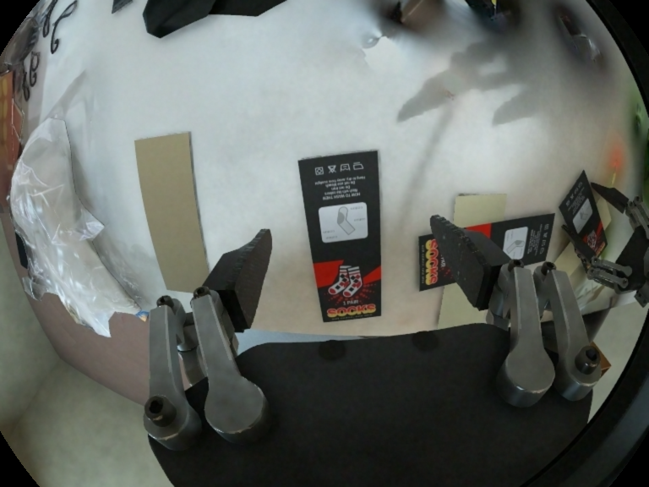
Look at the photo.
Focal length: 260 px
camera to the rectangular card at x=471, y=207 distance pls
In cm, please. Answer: 21.8 cm.
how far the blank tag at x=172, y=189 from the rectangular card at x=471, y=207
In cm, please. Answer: 28.5 cm.
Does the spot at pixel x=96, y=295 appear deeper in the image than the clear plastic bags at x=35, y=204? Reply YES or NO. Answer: YES.
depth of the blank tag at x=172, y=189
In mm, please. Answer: 213 mm.
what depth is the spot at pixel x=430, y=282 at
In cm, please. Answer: 25.4 cm.
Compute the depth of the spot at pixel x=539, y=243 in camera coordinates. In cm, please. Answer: 22.9 cm.
